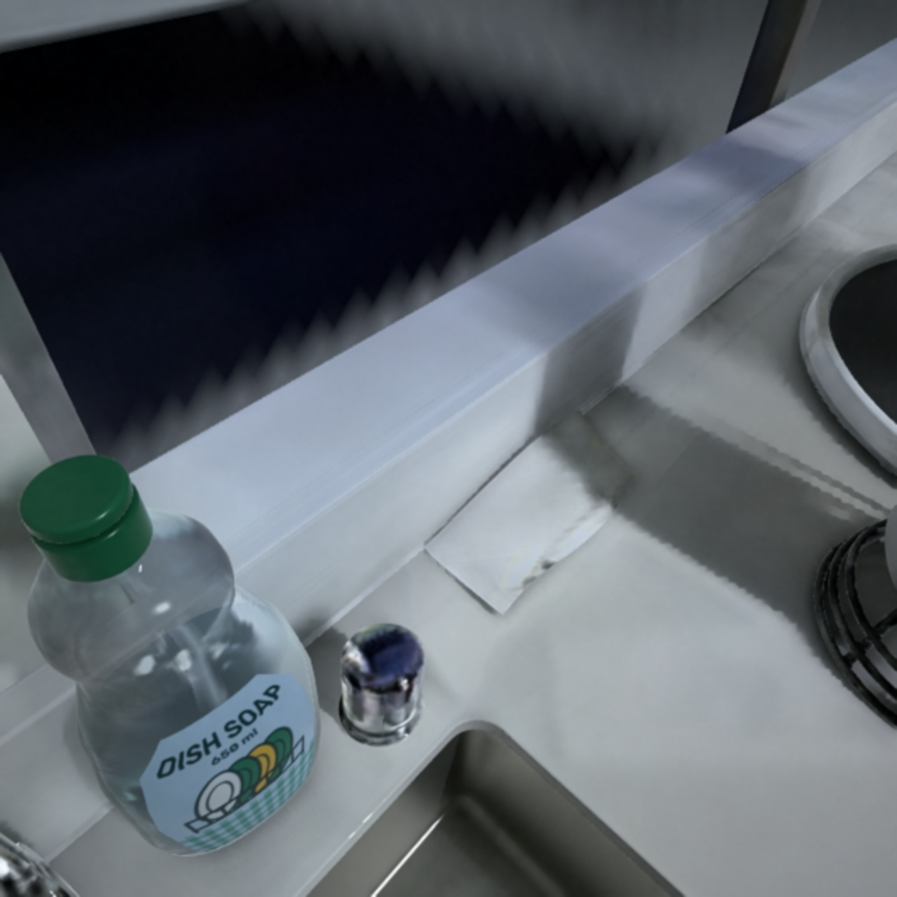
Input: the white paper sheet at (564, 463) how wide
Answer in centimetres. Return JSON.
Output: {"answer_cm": 7.4}
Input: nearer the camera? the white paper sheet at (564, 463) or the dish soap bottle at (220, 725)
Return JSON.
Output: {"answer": "dish soap bottle"}
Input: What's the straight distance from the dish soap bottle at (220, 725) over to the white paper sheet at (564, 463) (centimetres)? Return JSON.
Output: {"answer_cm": 30.8}
